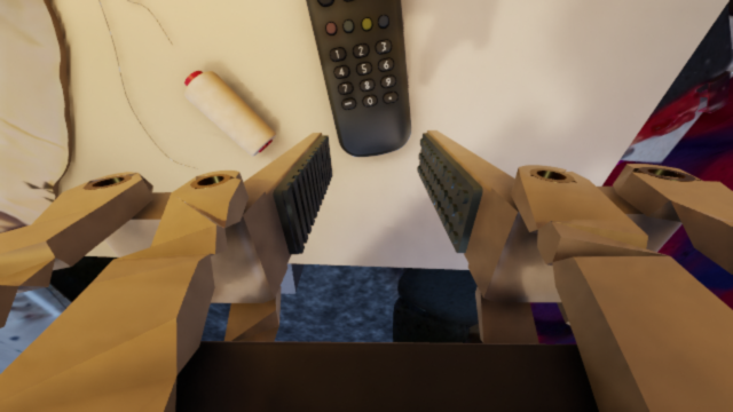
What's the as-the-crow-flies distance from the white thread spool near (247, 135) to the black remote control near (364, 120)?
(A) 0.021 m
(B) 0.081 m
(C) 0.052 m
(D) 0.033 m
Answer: (B)
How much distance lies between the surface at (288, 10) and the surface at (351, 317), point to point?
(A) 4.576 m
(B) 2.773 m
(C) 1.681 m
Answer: (C)
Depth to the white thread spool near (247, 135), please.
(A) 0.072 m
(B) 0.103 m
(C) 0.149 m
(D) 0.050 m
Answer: (C)
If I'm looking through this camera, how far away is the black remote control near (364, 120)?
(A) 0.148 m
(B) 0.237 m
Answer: (A)
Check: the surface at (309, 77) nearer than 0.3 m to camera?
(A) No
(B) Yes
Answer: (B)
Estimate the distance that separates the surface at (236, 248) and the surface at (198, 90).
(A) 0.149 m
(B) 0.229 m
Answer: (A)
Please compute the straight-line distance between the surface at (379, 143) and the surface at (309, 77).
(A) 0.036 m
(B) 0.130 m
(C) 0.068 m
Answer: (C)
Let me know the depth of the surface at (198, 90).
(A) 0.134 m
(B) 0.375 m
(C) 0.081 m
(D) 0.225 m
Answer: (A)
